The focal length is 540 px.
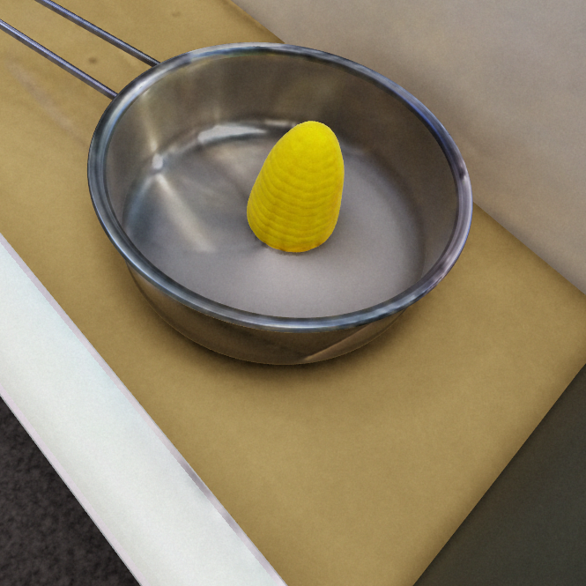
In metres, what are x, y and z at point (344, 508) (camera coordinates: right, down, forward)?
(0.014, 0.056, 0.142)

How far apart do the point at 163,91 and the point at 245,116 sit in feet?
0.12

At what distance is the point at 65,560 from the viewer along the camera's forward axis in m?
0.51

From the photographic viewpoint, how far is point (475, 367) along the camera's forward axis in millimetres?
169

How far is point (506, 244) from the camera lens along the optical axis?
19.8 cm

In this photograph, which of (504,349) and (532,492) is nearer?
(532,492)

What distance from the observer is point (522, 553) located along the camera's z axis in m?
0.10

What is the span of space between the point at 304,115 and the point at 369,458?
124mm

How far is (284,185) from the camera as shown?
0.524 ft

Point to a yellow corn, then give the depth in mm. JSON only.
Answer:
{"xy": [307, 177], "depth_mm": 156}

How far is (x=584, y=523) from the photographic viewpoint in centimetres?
8.9

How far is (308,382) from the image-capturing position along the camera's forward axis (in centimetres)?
15.8

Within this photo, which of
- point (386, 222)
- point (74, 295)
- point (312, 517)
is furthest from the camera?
point (386, 222)

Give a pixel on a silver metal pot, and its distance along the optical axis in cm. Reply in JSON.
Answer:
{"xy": [399, 173], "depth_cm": 19.3}

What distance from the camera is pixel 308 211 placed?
164 mm

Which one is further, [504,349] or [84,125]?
[84,125]

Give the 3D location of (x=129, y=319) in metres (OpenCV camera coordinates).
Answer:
(-0.047, 0.008, 0.160)

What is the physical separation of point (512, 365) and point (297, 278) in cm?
7.5

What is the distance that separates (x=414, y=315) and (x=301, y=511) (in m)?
0.07
